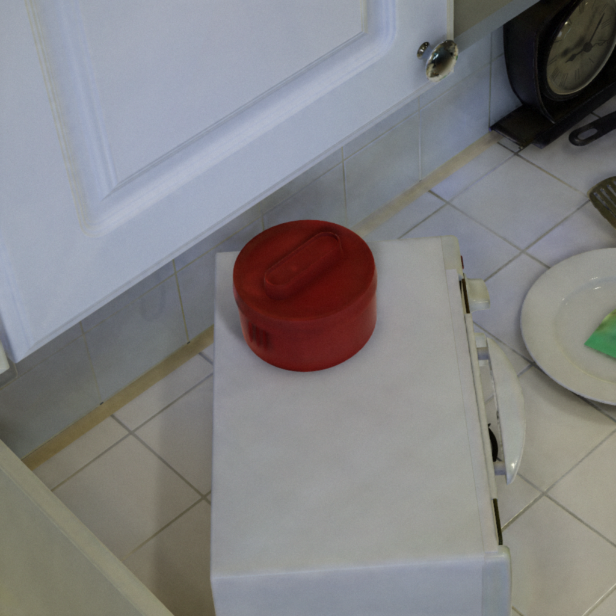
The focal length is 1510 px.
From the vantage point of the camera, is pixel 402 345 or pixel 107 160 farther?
pixel 402 345

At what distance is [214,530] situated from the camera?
1.144 metres

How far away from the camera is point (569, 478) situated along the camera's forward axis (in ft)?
4.600

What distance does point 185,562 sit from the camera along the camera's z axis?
136.8cm

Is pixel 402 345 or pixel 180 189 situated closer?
pixel 180 189

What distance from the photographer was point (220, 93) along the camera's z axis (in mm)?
895

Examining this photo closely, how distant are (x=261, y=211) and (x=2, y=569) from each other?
43.8 centimetres

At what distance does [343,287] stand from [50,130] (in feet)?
1.491

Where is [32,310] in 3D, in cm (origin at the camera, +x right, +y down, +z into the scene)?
(-16.0, 0.1, 87.9)

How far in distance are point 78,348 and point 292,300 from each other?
28.7 cm

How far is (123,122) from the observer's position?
851mm

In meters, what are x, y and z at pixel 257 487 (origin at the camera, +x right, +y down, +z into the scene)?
(-0.039, 0.139, 1.169)

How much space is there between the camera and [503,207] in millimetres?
1656

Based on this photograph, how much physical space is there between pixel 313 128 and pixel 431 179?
728 mm

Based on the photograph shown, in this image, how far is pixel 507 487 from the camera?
1.400 metres

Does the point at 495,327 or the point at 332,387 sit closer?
the point at 332,387

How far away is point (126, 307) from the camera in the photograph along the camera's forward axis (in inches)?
56.71
